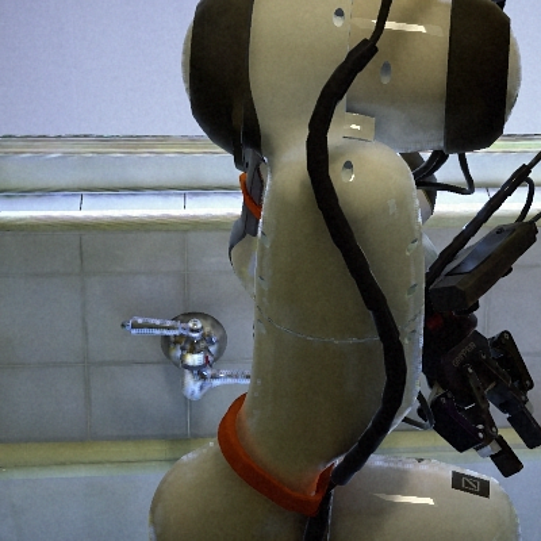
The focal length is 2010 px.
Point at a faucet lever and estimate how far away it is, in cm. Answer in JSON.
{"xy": [154, 325], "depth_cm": 207.8}
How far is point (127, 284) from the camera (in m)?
2.148
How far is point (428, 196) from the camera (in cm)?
166.7
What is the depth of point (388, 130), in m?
1.271
